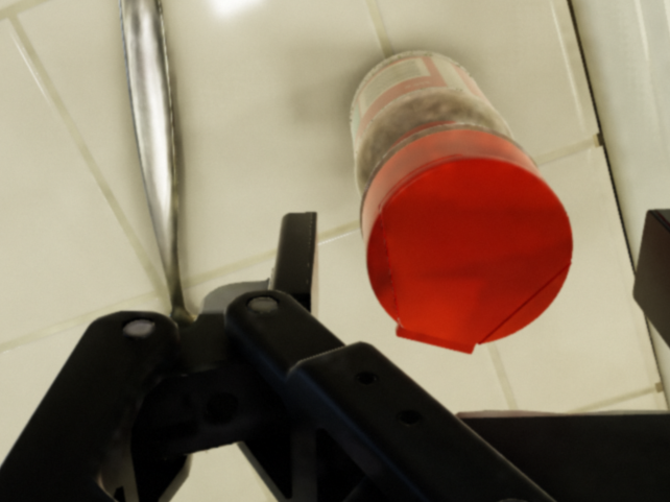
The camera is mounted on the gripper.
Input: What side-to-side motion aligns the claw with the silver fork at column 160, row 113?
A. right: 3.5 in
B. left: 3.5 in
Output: B. left: 3.5 in
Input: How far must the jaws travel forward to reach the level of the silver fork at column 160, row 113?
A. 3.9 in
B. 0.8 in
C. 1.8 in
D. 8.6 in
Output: A. 3.9 in
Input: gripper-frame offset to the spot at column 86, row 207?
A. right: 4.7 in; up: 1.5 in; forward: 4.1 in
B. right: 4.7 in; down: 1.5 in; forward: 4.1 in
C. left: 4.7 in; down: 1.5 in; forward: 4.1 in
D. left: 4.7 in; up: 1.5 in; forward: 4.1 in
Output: C. left: 4.7 in; down: 1.5 in; forward: 4.1 in
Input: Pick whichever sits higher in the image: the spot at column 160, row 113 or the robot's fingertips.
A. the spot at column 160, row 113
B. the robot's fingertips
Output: A. the spot at column 160, row 113
